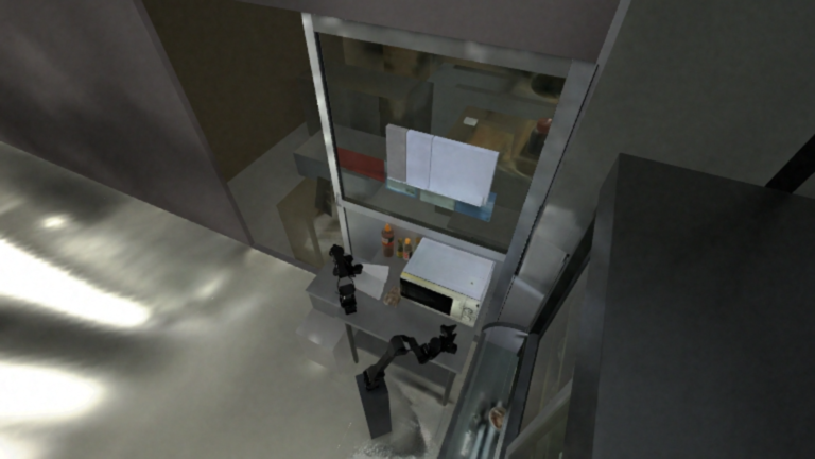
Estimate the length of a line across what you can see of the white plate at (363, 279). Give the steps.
Actual size ~ 19.3 cm
Edge pixels: (355, 277), (382, 291)
Apparent size = sqrt((382 - 355)**2 + (291 - 277)**2) = 30 px
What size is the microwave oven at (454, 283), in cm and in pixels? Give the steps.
Actual size ~ 46.3 cm
Edge pixels: (406, 265), (485, 295)
Apparent size = sqrt((485 - 406)**2 + (295 - 265)**2) = 85 px
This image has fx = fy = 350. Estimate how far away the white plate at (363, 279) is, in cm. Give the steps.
Distance = focal length * actual size / apparent size = 350 * 19.3 / 30 = 225.2 cm
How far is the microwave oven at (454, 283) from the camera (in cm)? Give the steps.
Distance = focal length * actual size / apparent size = 350 * 46.3 / 85 = 190.6 cm
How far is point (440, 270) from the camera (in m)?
1.998
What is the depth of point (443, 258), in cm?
205.8
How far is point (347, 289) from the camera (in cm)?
177.9
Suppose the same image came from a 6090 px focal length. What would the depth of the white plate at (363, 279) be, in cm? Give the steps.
Distance = focal length * actual size / apparent size = 6090 * 19.3 / 30 = 3917.9 cm
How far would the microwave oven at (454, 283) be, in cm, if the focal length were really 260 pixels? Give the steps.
Distance = focal length * actual size / apparent size = 260 * 46.3 / 85 = 141.6 cm
